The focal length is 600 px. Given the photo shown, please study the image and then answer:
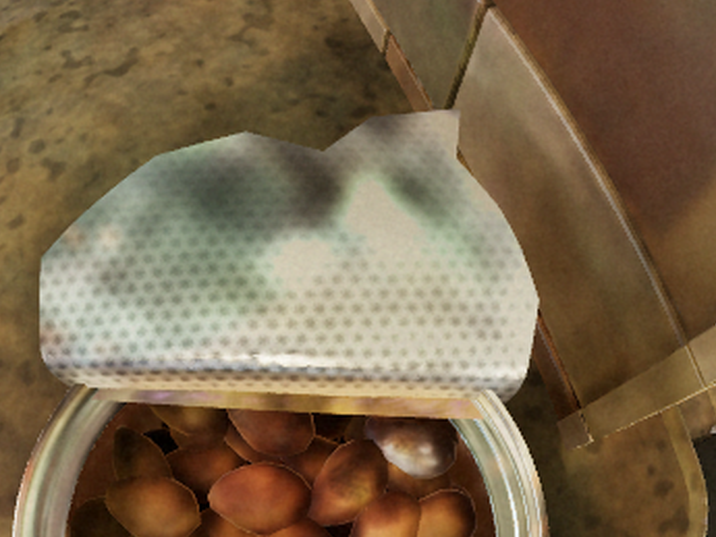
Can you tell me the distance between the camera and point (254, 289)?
87 mm

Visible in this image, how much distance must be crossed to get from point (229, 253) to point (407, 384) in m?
0.034

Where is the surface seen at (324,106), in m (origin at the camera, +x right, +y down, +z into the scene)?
(-0.010, -0.053, 0.193)

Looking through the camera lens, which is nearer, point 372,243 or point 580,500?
point 372,243

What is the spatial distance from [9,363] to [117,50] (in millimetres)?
119

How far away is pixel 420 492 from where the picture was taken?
102 mm

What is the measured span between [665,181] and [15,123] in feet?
0.639

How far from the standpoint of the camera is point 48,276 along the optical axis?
0.084m

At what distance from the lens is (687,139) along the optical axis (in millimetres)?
90

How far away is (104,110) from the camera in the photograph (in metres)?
0.187

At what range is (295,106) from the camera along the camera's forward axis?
0.631 ft

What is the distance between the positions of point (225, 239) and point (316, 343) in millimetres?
21

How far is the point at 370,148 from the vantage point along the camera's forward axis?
10.1 centimetres

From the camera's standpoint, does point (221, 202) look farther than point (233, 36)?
No

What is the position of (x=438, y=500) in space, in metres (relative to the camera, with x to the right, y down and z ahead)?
(0.015, 0.040, 0.099)

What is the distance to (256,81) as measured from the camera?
19.6cm
